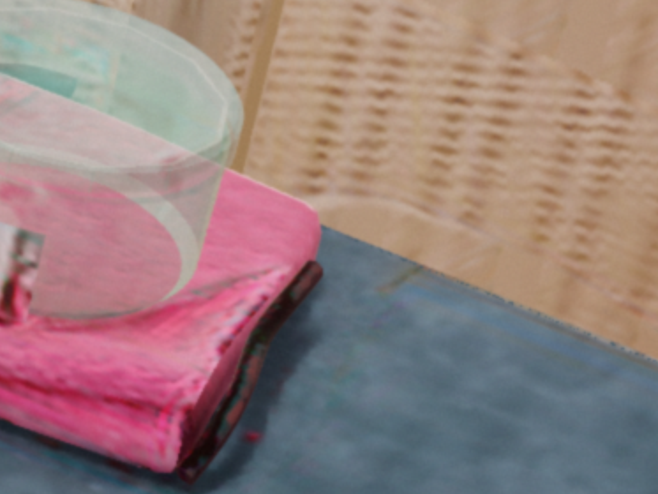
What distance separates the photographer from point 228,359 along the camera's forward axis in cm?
128.3

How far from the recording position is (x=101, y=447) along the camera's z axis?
1250mm

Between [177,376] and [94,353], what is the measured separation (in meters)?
0.026

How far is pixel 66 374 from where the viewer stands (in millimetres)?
1247

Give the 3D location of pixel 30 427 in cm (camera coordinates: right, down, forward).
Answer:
(-9.0, 5.4, 125.4)

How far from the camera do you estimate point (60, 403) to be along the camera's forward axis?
1.246 metres

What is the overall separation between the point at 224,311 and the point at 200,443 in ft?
0.206

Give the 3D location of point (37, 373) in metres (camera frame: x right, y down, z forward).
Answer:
(-0.087, 0.038, 1.247)

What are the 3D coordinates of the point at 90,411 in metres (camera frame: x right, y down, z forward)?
(-0.071, 0.049, 1.245)

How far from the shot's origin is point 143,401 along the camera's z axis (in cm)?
124.5

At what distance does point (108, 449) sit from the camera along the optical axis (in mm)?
1249

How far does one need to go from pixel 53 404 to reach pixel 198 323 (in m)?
0.063

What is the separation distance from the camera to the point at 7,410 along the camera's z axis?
1251 mm

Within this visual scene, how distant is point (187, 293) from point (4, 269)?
0.235 feet

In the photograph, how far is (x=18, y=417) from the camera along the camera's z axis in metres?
1.252

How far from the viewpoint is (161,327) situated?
4.202 feet

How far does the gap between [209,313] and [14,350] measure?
7.2cm
